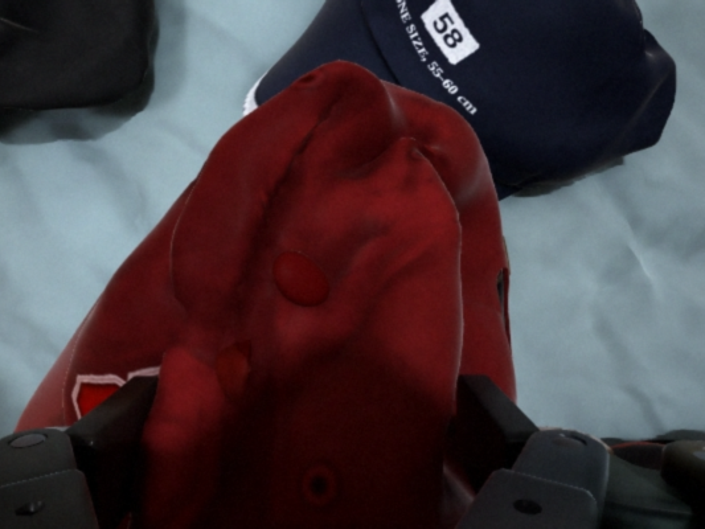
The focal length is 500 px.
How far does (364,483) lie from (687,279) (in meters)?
0.291

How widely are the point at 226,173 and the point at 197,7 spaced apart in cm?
23.0

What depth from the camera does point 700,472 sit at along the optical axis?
0.236ft

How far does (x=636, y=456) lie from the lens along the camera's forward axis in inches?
9.60

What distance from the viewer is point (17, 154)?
298mm

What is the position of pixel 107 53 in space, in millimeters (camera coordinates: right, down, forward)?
(-130, -112, 263)

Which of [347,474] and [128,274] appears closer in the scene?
[347,474]

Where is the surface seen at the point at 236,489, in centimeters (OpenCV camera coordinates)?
(-2.5, 4.8, 10.7)

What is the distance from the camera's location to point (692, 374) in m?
0.295

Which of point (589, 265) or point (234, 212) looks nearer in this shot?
point (234, 212)

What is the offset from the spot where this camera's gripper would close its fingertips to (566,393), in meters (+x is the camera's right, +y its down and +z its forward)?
(0.131, 0.036, 0.156)

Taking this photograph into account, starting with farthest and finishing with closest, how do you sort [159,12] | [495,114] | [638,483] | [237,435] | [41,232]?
[159,12] → [41,232] → [495,114] → [237,435] → [638,483]

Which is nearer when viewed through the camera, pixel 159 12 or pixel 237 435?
pixel 237 435

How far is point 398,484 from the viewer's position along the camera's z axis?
0.306 ft

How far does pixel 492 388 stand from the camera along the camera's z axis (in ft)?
0.376

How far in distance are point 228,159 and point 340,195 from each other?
2.9cm

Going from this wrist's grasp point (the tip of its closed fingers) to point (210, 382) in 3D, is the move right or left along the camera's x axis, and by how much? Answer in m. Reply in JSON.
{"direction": "left", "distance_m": 0.023}

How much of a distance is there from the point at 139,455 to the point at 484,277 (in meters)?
0.125

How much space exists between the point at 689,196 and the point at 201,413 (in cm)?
30.5

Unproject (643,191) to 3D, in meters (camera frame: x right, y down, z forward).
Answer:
(0.167, -0.042, 0.298)

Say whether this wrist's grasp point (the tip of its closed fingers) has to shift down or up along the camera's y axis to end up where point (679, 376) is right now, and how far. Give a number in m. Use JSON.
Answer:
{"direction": "down", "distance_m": 0.027}

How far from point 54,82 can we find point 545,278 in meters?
0.285

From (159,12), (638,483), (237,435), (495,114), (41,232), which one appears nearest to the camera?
(638,483)

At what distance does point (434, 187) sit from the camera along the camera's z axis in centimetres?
13.1

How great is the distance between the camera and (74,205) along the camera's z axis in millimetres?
288

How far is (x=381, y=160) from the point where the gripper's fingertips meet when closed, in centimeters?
6.9

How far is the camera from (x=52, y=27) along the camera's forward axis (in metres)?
0.263
